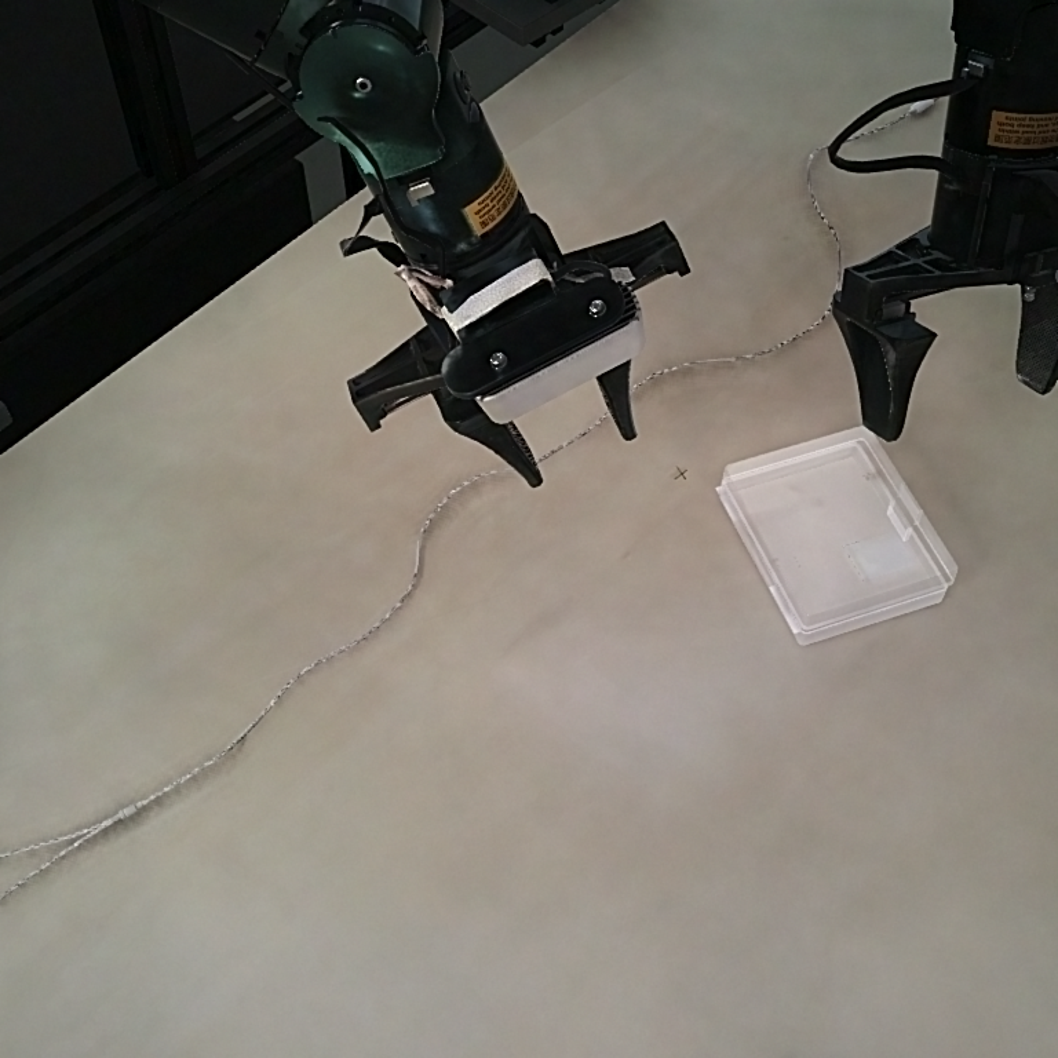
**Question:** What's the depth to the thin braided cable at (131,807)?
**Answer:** Maybe 73.9 centimeters.

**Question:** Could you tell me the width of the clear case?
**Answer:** Maybe 9.4 centimeters.

